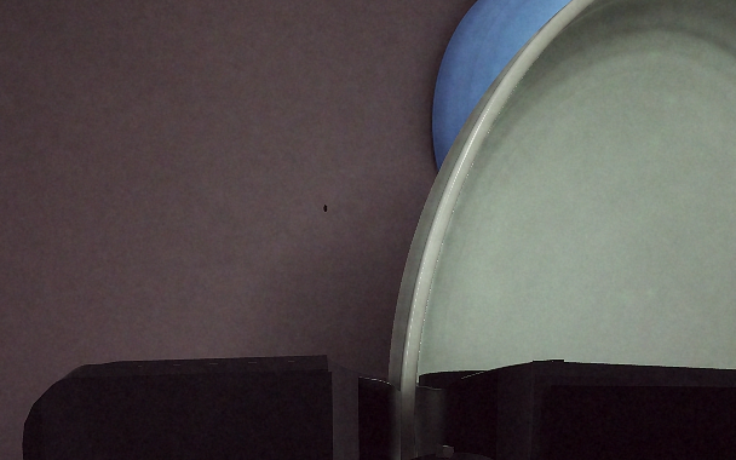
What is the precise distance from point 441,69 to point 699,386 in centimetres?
22.6

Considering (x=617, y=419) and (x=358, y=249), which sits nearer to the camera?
(x=617, y=419)

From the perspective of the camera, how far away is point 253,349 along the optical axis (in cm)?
24.8

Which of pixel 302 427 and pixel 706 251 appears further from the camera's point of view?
pixel 706 251

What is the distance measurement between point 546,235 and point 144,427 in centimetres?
12.3

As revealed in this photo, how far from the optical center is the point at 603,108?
17.2cm

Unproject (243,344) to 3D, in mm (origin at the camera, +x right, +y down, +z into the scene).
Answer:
(-45, 42, 246)

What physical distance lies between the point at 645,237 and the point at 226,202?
138 millimetres

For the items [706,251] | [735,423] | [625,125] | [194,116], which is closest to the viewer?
[735,423]

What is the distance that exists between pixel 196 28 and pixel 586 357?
0.534 feet

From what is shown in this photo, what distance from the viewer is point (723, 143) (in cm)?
19.8

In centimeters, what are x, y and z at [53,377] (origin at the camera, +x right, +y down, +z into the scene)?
(-10.1, 4.7, 21.6)

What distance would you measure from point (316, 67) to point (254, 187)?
0.051 meters

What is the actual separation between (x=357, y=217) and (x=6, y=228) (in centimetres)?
12.1

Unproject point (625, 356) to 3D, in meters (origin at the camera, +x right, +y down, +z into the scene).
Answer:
(0.070, 0.035, 0.183)

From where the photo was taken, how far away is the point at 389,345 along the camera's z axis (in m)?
0.276

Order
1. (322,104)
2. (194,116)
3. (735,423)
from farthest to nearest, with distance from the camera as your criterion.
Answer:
(322,104), (194,116), (735,423)

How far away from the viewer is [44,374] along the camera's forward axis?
0.703 ft

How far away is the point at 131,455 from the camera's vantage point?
0.205 ft

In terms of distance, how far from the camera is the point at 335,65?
25.4 cm

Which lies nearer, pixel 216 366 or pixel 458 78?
pixel 216 366

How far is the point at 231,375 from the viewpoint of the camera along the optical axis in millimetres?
62

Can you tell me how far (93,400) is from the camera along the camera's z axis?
0.062m
